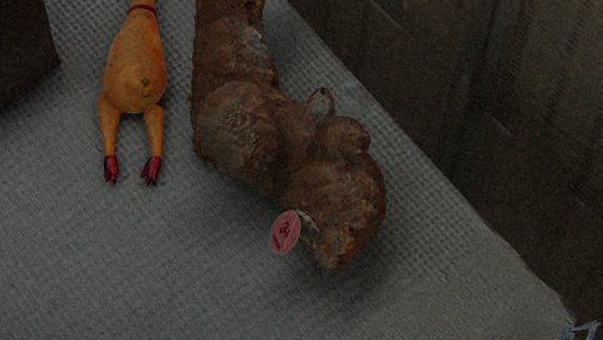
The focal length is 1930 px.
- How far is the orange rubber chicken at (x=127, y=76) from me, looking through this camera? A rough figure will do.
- ~7 feet.
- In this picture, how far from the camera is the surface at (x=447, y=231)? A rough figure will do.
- ~7 feet.
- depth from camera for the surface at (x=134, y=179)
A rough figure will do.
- ~7 feet.
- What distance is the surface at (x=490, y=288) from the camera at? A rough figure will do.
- ~7 feet.
